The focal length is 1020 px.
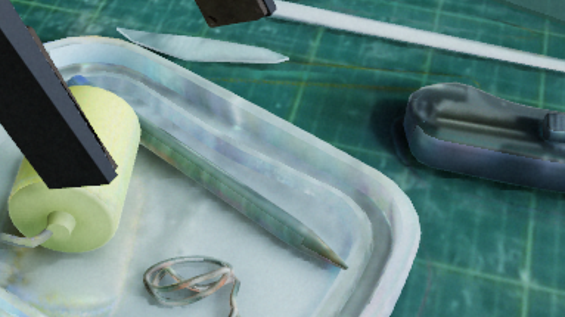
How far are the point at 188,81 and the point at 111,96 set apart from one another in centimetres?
5.4

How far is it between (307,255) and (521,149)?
9.3 cm

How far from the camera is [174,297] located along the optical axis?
0.350 meters

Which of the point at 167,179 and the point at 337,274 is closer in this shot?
the point at 337,274

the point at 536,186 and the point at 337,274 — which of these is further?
the point at 536,186

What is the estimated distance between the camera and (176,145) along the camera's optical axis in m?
0.389

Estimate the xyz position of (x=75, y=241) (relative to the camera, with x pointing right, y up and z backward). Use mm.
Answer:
(-72, -29, -353)

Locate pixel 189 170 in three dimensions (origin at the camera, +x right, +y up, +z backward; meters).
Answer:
(-0.035, -0.004, -0.385)

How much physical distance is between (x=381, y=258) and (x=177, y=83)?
0.115m

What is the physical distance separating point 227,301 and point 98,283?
0.045 meters

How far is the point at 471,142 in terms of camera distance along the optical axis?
39.1 centimetres

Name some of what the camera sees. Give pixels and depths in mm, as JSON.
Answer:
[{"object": "long thin white strip", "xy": [407, 33], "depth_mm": 460}]

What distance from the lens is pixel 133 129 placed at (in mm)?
369

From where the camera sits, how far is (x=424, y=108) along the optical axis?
1.319 feet

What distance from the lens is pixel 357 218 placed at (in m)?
0.375

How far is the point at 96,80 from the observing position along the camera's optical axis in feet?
1.378

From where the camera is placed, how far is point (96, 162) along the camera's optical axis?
265mm
